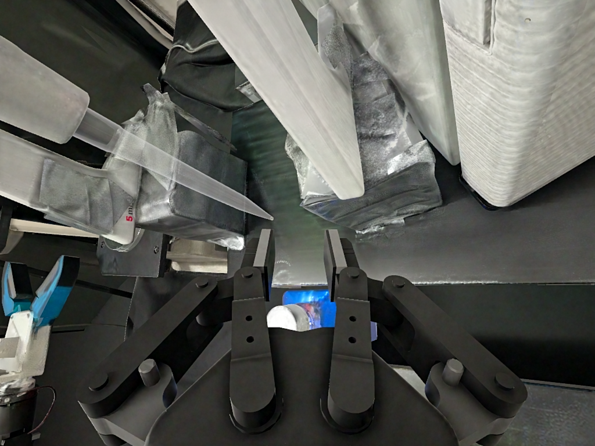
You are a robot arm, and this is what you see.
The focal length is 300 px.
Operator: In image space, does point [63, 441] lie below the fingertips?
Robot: yep
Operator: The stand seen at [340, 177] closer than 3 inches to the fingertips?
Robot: yep
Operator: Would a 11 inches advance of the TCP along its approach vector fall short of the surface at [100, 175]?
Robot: nope
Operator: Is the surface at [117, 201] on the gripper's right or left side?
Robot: left
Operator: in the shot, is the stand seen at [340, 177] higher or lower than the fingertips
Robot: higher
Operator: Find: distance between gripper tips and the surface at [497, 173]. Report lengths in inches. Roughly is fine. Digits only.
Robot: 5
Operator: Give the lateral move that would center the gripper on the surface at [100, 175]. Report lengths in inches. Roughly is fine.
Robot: 8 left
